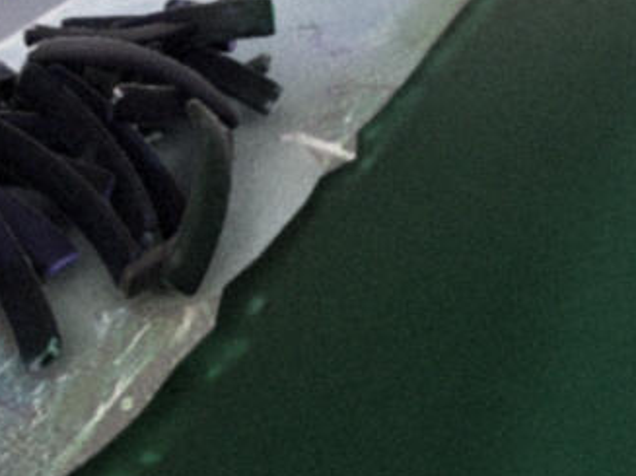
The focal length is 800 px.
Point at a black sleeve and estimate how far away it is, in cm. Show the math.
Pixel: (121, 53)
Opposite edges: (42, 40), (231, 103)
Size in pixels = √((231 - 42)² + (103 - 40)²) = 199 px
Real size ≈ 12.4 cm
Depth = focal length · real size / size in pixels = 800 · 12.4 / 199 = 49.8 cm
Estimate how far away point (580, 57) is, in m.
0.62
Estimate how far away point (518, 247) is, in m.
0.46
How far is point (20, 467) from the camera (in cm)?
36.2
